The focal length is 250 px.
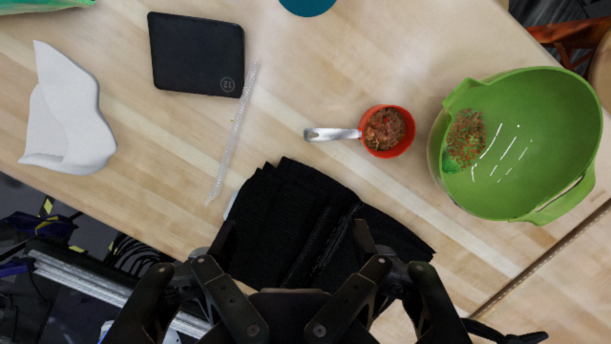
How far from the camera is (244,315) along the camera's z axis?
0.328 feet

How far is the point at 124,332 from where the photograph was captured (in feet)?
0.321

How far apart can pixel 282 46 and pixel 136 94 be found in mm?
218

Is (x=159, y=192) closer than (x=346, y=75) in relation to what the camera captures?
No

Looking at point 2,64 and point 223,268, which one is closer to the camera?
point 223,268

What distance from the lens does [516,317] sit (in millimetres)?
499

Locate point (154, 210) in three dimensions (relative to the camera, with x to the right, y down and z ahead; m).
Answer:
(-0.253, 0.065, 0.412)

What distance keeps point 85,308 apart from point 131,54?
1.791ft

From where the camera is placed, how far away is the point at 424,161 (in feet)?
1.275

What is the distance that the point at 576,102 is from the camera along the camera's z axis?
29.3 cm

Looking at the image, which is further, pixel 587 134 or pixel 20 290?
pixel 20 290

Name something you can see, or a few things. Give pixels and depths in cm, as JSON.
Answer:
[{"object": "clear plastic tube", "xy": [235, 132], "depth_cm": 35.4}, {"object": "thin black rectangular slab", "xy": [216, 70], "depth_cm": 32.8}, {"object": "green mixing bowl", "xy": [524, 133], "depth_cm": 35.5}, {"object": "crumpled white wipe", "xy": [63, 122], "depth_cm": 32.0}, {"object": "red measuring cup", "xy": [329, 136], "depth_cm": 34.1}]

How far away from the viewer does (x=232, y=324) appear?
0.097 m

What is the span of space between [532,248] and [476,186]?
0.204 m

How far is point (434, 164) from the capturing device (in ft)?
1.008

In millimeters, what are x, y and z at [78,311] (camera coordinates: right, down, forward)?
(-489, 300, 532)

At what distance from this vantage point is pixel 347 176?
0.396 metres

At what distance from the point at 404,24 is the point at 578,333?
71.2 centimetres
